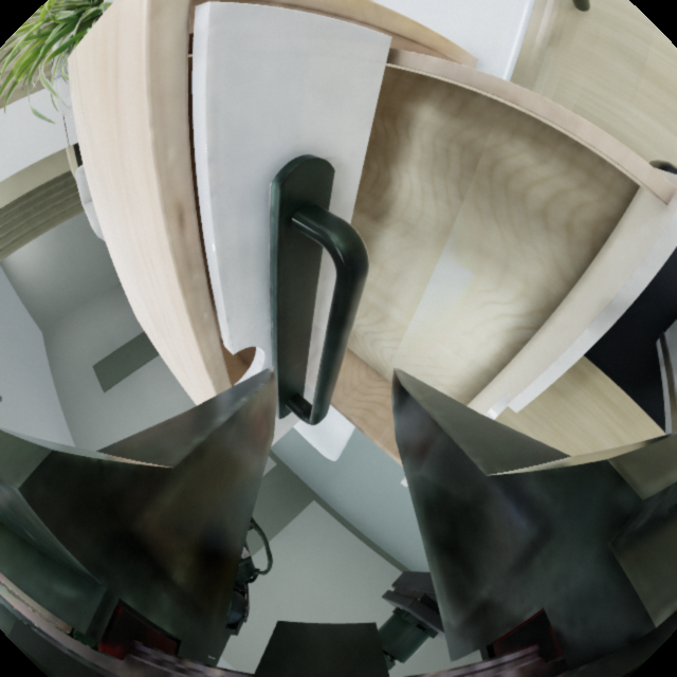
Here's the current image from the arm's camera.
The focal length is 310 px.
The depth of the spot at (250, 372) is 17.9 centimetres.
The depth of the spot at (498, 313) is 20.7 centimetres.
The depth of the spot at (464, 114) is 14.4 centimetres.
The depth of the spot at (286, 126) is 8.2 centimetres.
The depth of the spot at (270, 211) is 10.3 centimetres.
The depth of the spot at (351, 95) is 9.1 centimetres.
